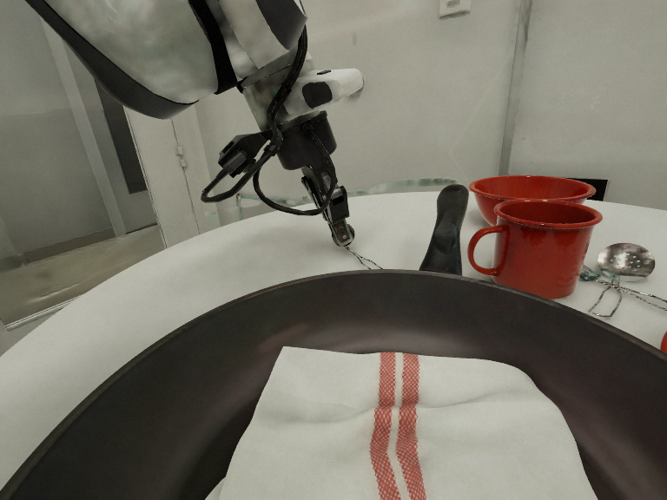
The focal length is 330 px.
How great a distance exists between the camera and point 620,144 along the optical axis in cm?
72.3

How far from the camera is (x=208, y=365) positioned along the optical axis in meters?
0.23

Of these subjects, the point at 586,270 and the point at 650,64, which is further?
the point at 650,64

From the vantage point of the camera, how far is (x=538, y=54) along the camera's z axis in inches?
29.36

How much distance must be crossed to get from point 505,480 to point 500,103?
36.07 inches

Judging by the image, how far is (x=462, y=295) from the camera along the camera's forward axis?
0.26m

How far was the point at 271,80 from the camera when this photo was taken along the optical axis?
13.19 inches

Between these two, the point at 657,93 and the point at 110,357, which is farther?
the point at 657,93

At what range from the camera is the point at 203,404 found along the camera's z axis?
0.21 metres

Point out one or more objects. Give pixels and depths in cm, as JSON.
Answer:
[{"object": "red mug", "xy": [554, 259], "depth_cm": 30.2}, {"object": "silver utensil", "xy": [585, 276], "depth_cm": 35.1}, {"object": "small steel skimmer", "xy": [604, 263], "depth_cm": 36.1}]

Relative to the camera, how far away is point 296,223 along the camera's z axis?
23.64 inches

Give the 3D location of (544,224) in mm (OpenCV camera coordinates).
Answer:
(188, -23, 290)

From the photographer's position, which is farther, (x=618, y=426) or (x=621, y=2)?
(x=621, y=2)

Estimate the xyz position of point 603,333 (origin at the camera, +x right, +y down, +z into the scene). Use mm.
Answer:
(160, 50, 193)

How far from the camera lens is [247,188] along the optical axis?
1.50m

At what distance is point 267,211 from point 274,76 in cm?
114.2

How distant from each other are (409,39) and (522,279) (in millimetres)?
835

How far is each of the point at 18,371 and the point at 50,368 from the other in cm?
2.7
